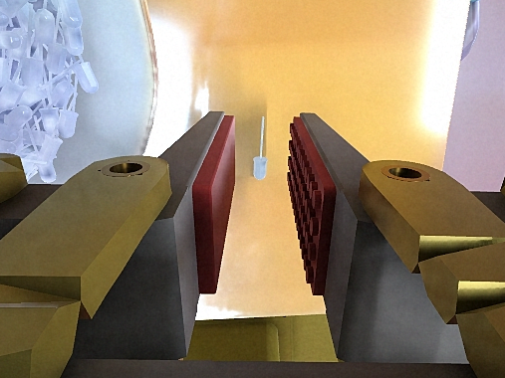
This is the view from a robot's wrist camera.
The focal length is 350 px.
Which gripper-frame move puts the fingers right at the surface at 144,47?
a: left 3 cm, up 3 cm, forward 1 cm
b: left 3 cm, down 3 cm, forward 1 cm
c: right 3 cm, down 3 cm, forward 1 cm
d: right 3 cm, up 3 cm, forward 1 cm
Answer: a
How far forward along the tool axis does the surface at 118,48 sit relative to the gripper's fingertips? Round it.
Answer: 1 cm
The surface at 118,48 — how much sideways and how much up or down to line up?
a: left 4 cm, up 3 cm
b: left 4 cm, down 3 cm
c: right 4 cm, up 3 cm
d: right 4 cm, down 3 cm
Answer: a
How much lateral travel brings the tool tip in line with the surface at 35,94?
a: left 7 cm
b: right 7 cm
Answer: a
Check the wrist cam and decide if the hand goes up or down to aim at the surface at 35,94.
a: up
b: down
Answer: a
